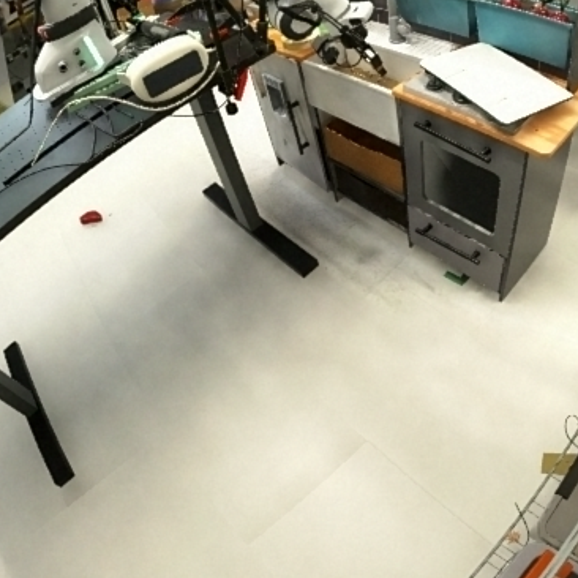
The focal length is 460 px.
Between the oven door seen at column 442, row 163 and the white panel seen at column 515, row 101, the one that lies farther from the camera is the oven door.
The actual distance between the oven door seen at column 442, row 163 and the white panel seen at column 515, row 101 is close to 27.3 cm.
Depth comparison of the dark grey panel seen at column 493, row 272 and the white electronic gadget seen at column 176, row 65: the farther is the dark grey panel.
